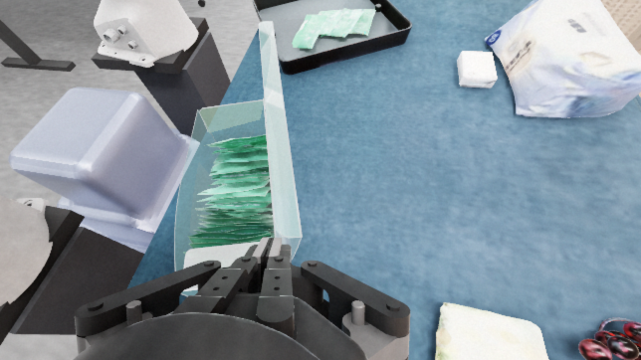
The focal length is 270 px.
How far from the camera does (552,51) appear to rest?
41.7 cm

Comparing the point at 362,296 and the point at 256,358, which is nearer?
the point at 256,358

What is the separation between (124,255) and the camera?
0.453 meters

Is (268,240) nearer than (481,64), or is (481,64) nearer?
(268,240)

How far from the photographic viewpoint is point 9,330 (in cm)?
30.5

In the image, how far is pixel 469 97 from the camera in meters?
0.471

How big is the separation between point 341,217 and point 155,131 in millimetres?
442

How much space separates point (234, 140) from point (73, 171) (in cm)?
29.0

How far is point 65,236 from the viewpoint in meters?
0.356

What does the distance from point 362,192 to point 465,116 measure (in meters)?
0.223

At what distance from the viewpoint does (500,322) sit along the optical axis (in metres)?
0.279

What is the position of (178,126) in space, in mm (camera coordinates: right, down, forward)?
(-412, -153, 737)

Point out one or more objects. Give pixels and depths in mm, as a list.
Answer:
- green sachet [302, 37]: 566 mm
- small white tissue pack [469, 75]: 469 mm

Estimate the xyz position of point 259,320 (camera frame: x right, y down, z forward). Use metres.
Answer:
(-0.019, 0.043, 0.081)

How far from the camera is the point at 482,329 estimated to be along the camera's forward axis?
0.276m

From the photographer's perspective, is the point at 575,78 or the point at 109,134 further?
the point at 109,134

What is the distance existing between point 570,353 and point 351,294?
0.323m

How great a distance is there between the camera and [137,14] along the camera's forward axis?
46.9 centimetres
